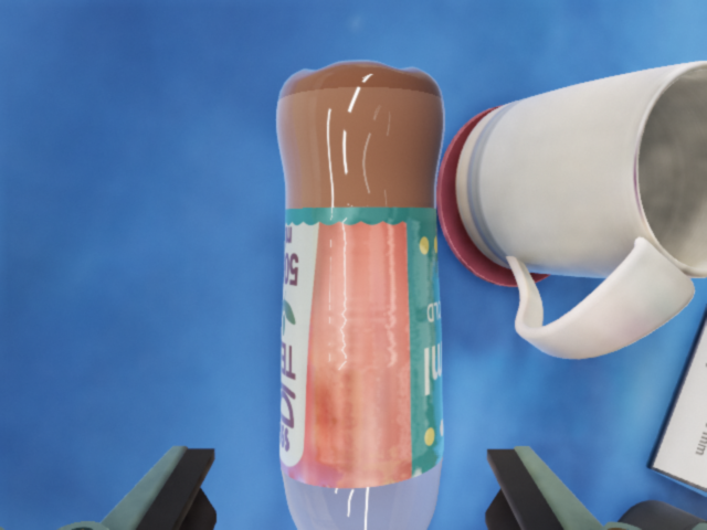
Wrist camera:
**Note to self: check how much farther the clear plastic bottle at 338,305 is from the camera than the spot at pixel 545,502.
1) 8 cm 2) 2 cm 3) 17 cm 4) 4 cm**
1

**Note to self: check how much farther the spot at pixel 552,242 is from the camera than the spot at pixel 619,193.
1) 4 cm 2) 9 cm 3) 6 cm 4) 13 cm**
1

**How far does the camera sit from the white mug at 577,195?
1) 43 cm 2) 81 cm 3) 152 cm 4) 23 cm**
4

**Could you check if the spot at pixel 692,409 is closer to the camera than 50 cm?
1) No 2) Yes**
2

